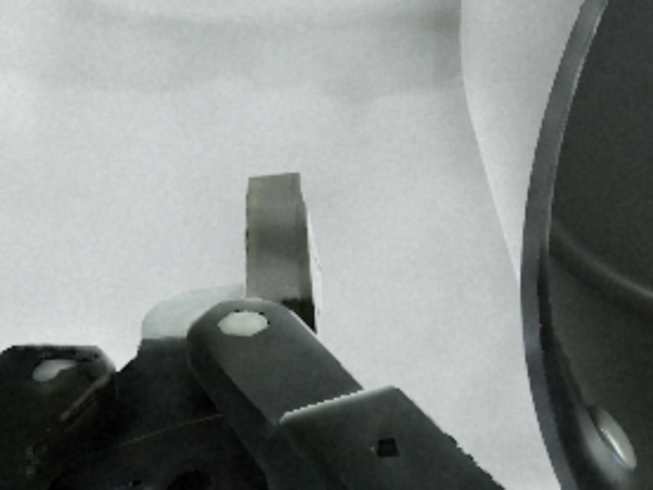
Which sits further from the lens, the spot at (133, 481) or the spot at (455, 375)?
The spot at (455, 375).
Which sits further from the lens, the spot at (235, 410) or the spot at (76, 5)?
The spot at (76, 5).
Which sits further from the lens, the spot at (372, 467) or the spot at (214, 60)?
The spot at (214, 60).
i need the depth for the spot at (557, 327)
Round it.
Approximately 21cm.
